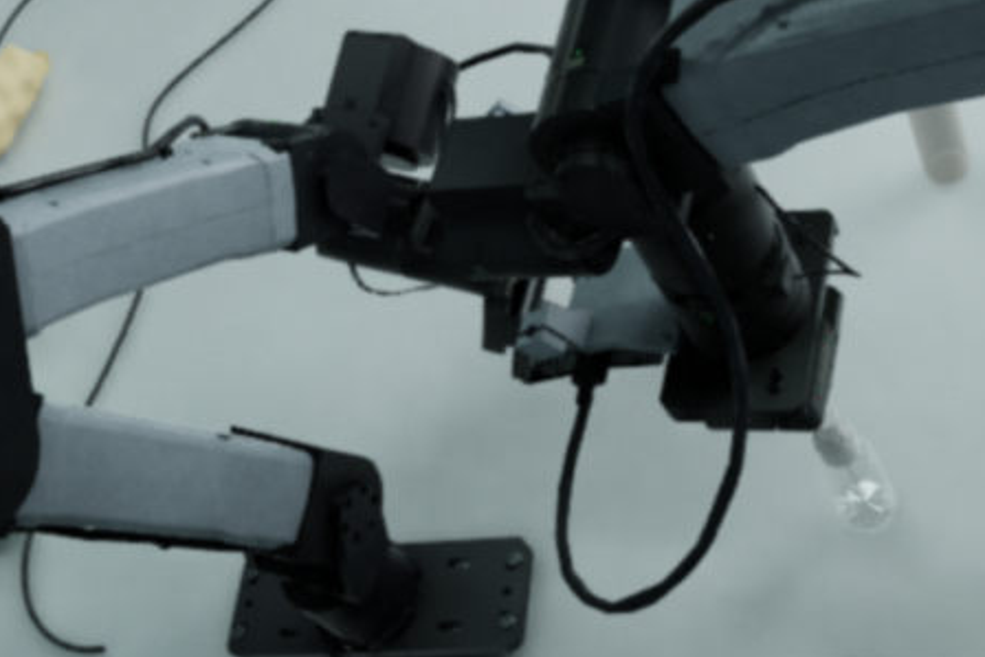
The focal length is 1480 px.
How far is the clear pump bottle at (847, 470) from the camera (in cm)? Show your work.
Actual span ≈ 3.2 cm
Opposite edges: (822, 483), (876, 456)
Span in the image = sqrt((876 - 822)^2 + (483 - 456)^2) = 60 px
Distance from the camera = focal length * actual span / span in the image = 1480 * 3.2 / 60 = 78.9 cm
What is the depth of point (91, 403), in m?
1.10
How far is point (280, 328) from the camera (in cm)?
107.4
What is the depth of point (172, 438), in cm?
70.8
